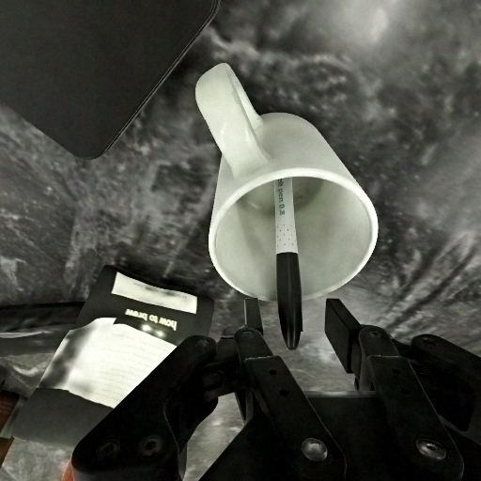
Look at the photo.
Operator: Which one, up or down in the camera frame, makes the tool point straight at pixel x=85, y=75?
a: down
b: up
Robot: b
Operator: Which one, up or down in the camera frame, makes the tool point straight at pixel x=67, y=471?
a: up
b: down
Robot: b
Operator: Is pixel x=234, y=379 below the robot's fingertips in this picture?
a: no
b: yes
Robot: b
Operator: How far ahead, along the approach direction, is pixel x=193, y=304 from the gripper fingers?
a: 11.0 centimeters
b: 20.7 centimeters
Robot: a
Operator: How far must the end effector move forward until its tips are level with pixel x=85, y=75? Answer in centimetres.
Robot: 1.9 centimeters
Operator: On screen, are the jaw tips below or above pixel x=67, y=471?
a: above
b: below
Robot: a
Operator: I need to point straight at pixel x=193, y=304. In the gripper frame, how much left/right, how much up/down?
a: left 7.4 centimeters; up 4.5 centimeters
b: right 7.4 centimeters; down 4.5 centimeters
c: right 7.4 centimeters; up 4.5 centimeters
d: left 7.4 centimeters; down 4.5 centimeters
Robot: d
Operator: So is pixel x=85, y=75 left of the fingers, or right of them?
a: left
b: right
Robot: a
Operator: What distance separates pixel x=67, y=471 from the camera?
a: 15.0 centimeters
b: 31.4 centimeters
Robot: b
